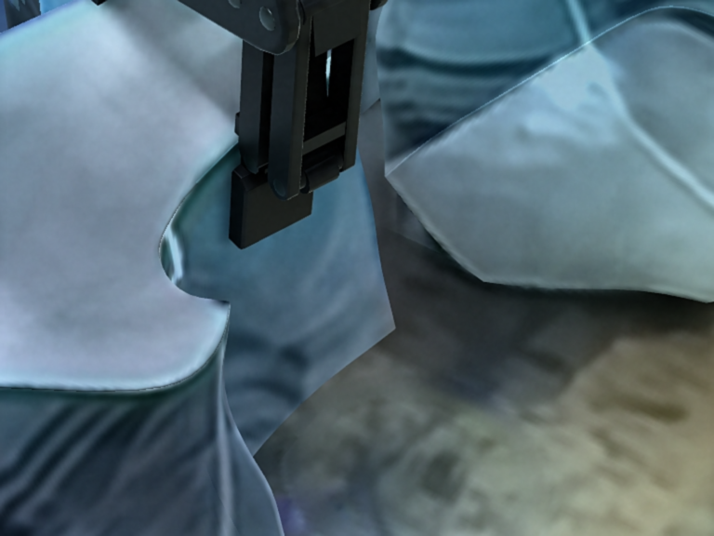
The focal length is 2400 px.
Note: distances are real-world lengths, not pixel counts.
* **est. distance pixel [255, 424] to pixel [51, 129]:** 10.0 centimetres
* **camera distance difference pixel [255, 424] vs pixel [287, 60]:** 10.3 centimetres
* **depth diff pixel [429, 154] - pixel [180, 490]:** 14.8 centimetres
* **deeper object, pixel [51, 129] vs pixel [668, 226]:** Pixel [668, 226]
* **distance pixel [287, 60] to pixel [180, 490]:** 8.7 centimetres
